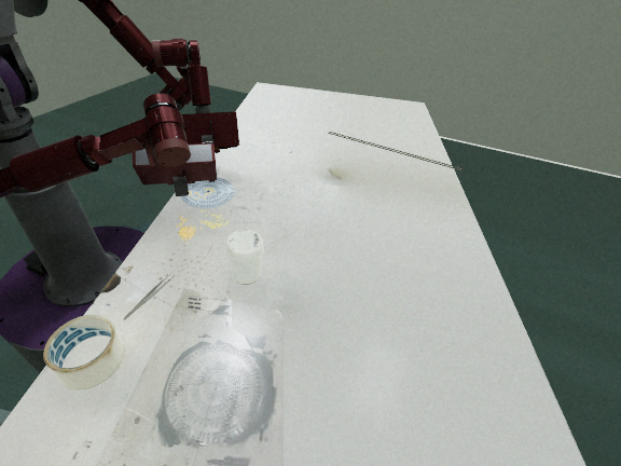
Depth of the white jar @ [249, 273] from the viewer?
Roughly 58.0 cm.
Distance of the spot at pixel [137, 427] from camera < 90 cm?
Yes.
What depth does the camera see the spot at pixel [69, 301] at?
97.2 cm.
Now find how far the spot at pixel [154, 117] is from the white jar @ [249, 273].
30.3 cm or so.
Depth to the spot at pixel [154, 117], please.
The camera is 45.6 cm from the spot at pixel [154, 117].
